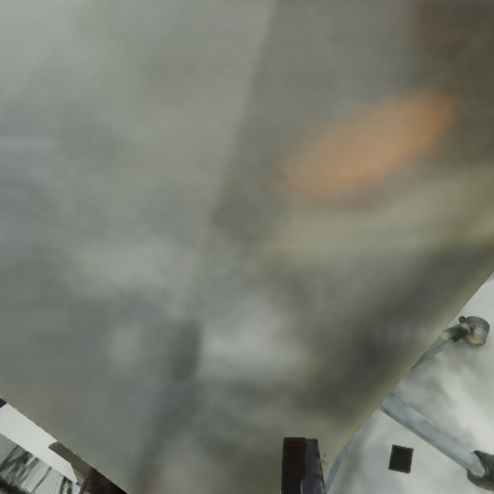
Q: Quick sanity check: is the spot at pixel 285,115 closer than 16 cm to the end effector tips? Write 1 for yes and 0 for no.
A: 1
Q: tcp to the spot at pixel 198,452 along the approach axis, how far
A: Approx. 2.8 cm.
Q: Tell me if the spot at pixel 198,452 is further right than the fingers. Write 1 for yes and 0 for no.
A: 0
